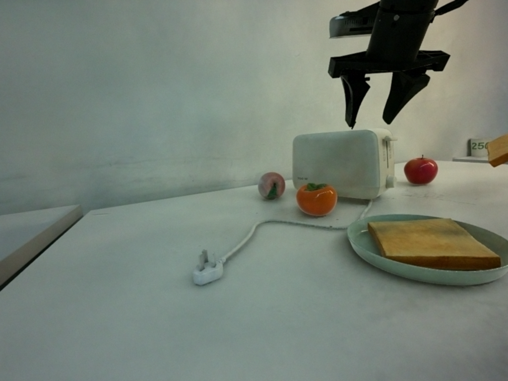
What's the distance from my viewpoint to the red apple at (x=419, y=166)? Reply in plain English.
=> The z-distance from the camera to the red apple at (x=419, y=166) is 67.0 cm.
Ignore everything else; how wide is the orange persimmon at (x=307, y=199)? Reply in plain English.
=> Side to side, the width of the orange persimmon at (x=307, y=199) is about 8.1 cm.
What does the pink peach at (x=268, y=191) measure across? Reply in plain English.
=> Measured across, the pink peach at (x=268, y=191) comes to 7.3 cm.
